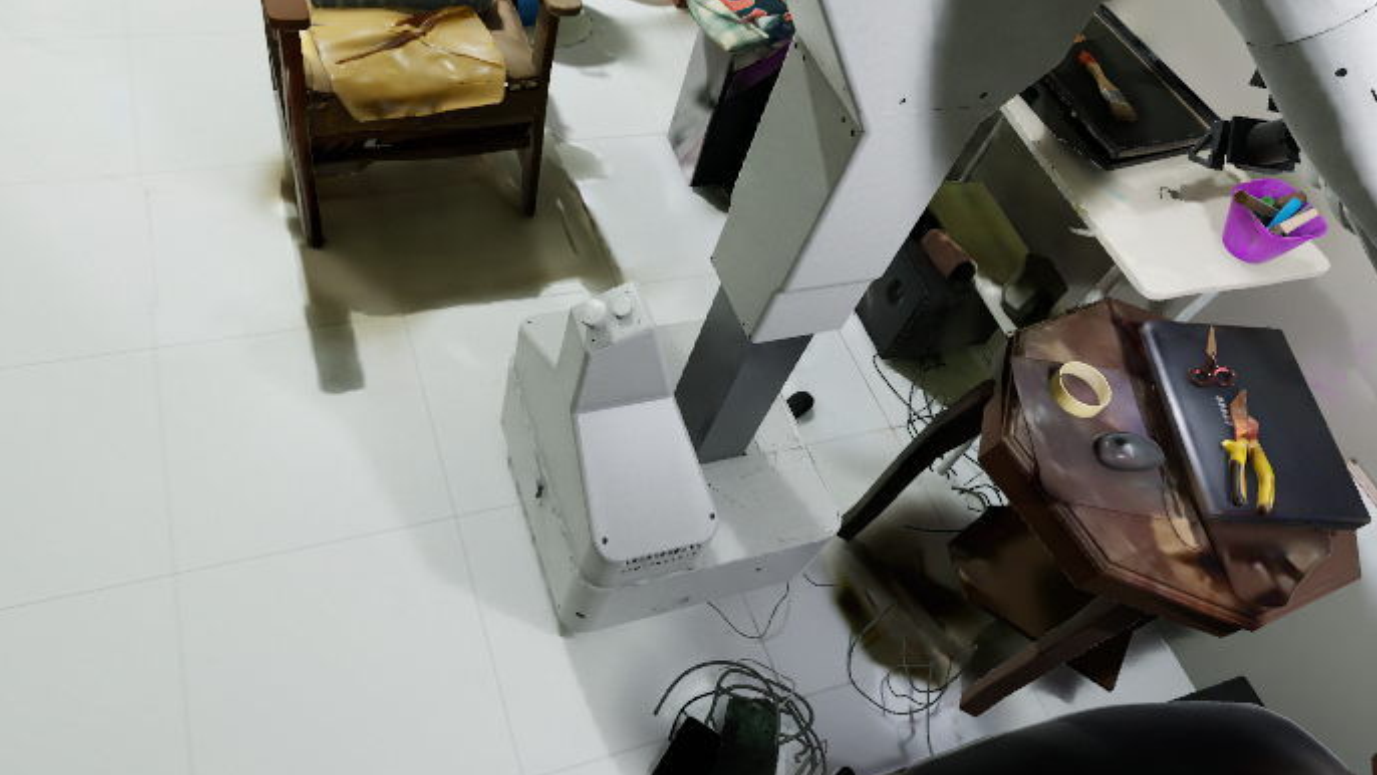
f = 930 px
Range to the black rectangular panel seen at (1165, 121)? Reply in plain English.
The distance between the camera and the black rectangular panel seen at (1165, 121) comes out to 1.59 metres.
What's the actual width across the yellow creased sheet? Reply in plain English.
The yellow creased sheet measures 0.37 metres across.
